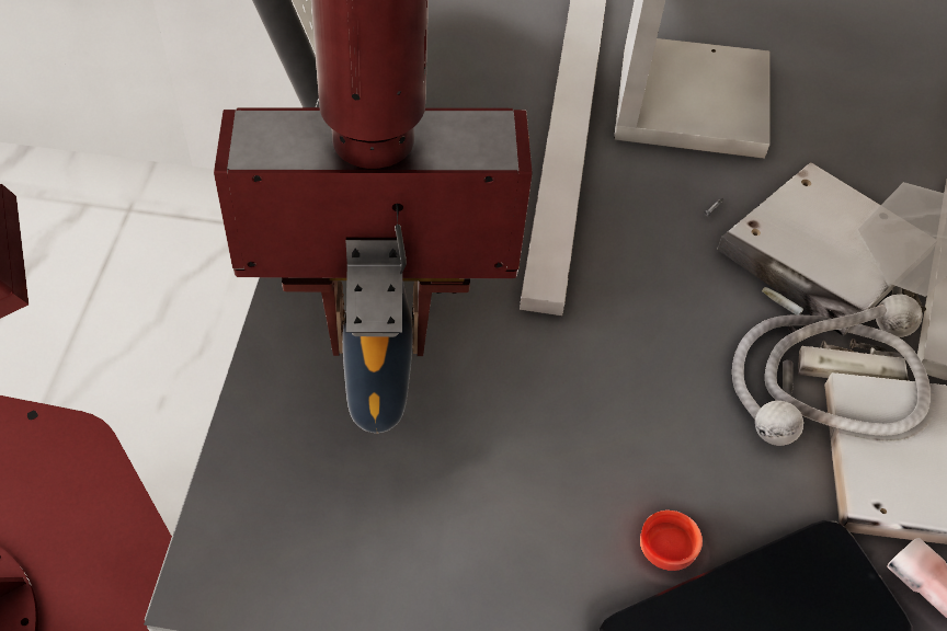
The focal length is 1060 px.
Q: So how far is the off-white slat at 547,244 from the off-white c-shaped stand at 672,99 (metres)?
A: Close to 0.181 m.
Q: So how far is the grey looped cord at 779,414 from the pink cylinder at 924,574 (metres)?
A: Close to 0.117 m.
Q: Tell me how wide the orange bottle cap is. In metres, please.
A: 0.034 m wide.
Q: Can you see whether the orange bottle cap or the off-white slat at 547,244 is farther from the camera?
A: The off-white slat is the more distant one.
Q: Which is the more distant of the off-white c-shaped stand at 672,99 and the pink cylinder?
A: The off-white c-shaped stand is the farther one.
